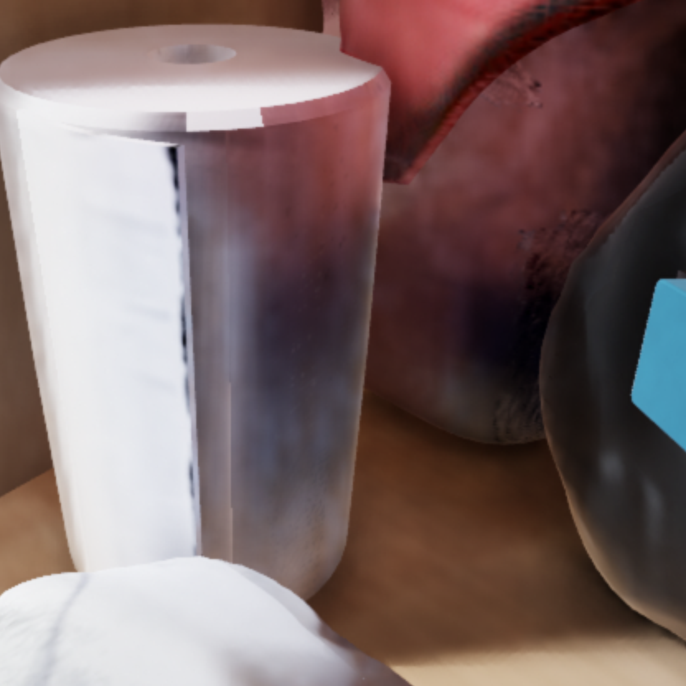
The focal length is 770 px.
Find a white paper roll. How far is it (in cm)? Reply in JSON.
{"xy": [205, 294], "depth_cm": 14.0}
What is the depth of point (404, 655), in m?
0.188
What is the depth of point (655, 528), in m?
0.159
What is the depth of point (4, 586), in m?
0.207
